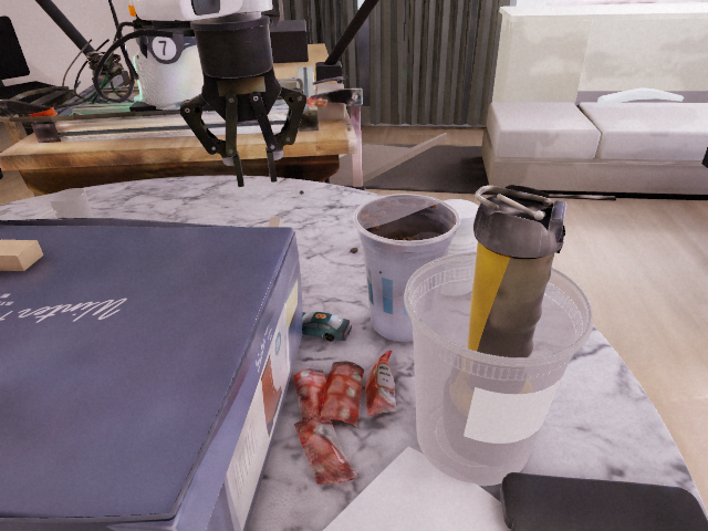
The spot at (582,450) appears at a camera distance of 37.2 centimeters.
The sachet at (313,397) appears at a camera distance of 41.6 centimeters.
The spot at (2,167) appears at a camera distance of 83.6 centimeters.
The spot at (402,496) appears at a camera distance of 34.0 centimeters.
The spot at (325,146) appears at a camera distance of 86.6 centimeters.
